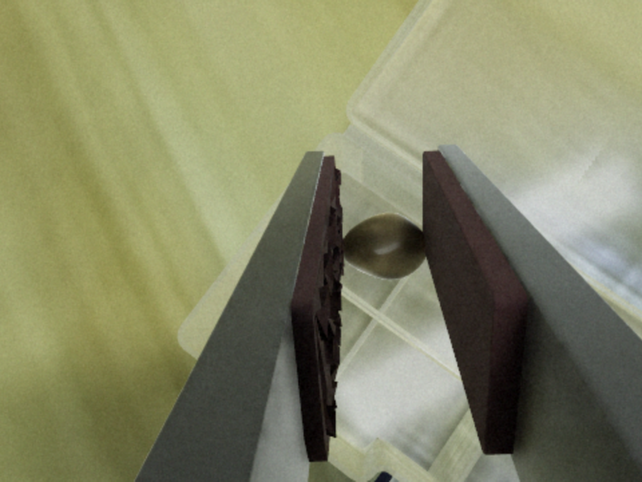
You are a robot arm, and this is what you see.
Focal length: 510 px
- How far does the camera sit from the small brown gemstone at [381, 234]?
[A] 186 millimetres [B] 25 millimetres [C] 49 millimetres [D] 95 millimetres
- [D] 95 millimetres
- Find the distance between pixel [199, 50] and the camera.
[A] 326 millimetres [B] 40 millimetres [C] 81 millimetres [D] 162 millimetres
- [D] 162 millimetres
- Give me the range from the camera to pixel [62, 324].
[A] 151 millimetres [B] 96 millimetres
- [A] 151 millimetres
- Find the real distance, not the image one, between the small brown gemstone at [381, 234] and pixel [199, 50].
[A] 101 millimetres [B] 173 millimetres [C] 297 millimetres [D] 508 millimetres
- [A] 101 millimetres
